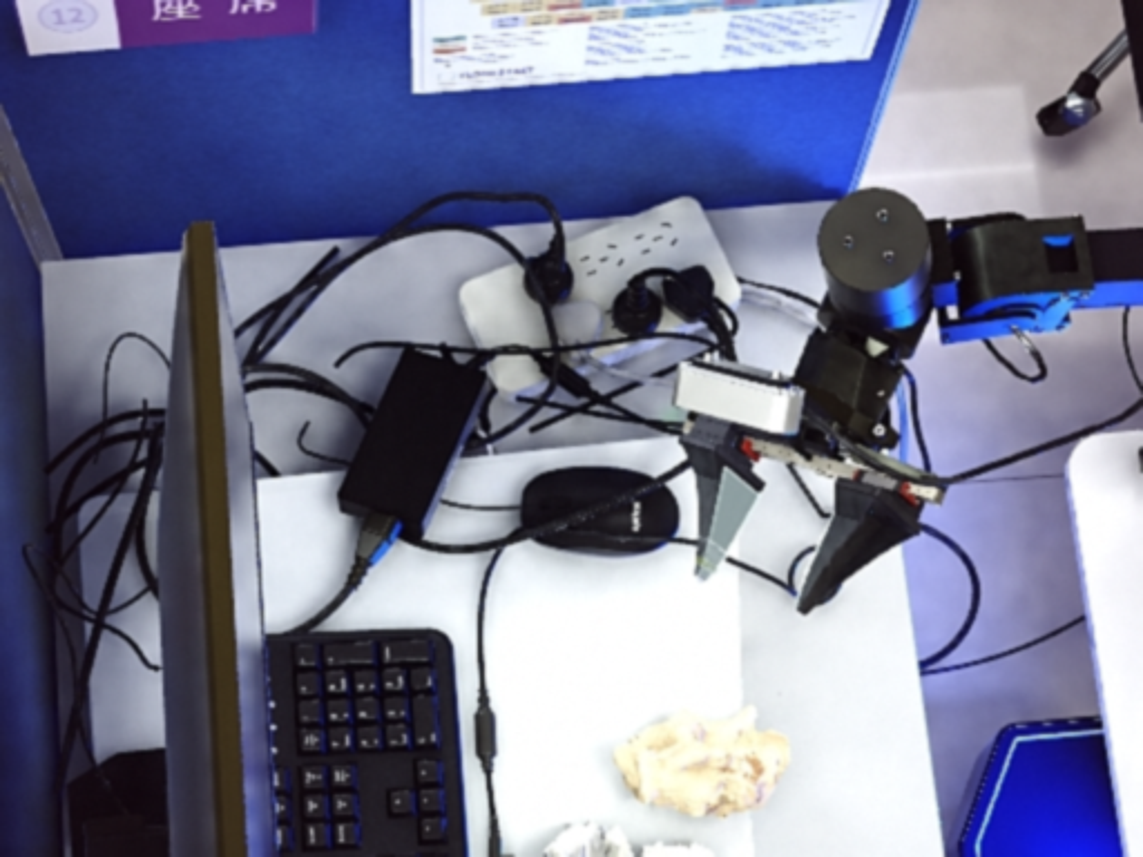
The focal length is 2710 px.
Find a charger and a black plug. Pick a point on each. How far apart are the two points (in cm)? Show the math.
Charger: at (380, 472), depth ≈ 184.7 cm
Black plug: at (628, 313), depth ≈ 192.4 cm
Gap across the image ≈ 20.3 cm
Depth gap = 192.4 - 184.7 = 7.7 cm
Distance = √(gap across the image² + depth gap²) = √(20.3² + 7.7²) = 21.7 cm
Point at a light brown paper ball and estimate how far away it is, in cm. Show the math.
Pixel: (688, 780)
Edge pixels: (699, 716), (705, 814)
Size in pixels = √((705 - 699)² + (814 - 716)²) = 98 px
Real size ≈ 6.5 cm
Distance = focal length × real size / size in pixels = 2710 × 6.5 / 98 = 179.7 cm
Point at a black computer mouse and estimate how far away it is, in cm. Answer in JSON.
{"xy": [563, 501], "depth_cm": 183.8}
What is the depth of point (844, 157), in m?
1.936
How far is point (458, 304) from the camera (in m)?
1.976
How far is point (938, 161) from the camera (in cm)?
281.9
